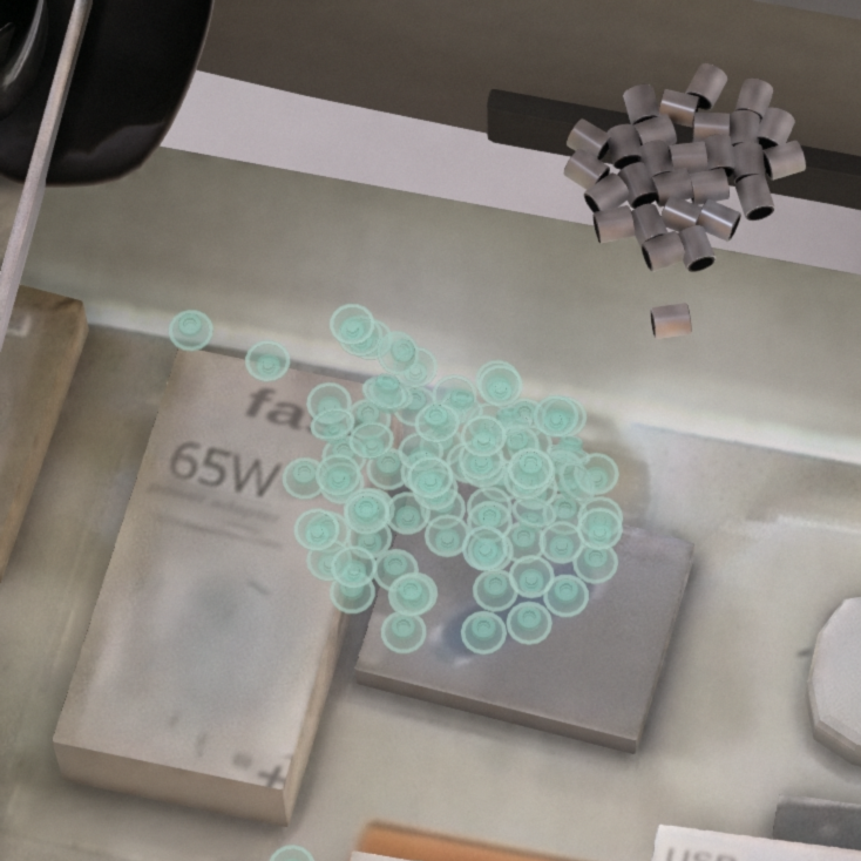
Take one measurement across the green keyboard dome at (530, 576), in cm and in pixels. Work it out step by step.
Actual size ≈ 1.4 cm
Edge pixels: (509, 576), (554, 576)
Size in the image = 554 − 509 = 45 px
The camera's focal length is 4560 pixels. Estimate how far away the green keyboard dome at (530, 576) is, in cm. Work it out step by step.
Depth = focal length × actual size ÷ size in the image = 4560 × 1.4 ÷ 45 = 141.9 cm
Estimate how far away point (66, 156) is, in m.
1.44
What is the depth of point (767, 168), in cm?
144.9
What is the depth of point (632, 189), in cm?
143.7
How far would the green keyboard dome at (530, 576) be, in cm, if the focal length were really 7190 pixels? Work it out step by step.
Depth = focal length × actual size ÷ size in the image = 7190 × 1.4 ÷ 45 = 223.7 cm
